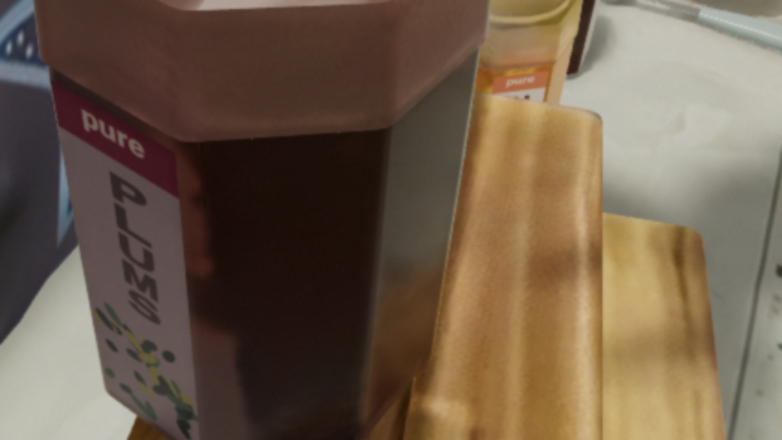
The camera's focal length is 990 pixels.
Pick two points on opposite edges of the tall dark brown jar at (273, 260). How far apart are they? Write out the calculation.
Physical size ≈ 6.5 cm
Endpoints: (83, 269), (448, 252)
Apparent size = √((448 - 83)² + (269 - 252)²) = 365 px
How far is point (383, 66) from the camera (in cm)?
13.3
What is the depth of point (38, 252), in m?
0.403
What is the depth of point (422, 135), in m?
0.153
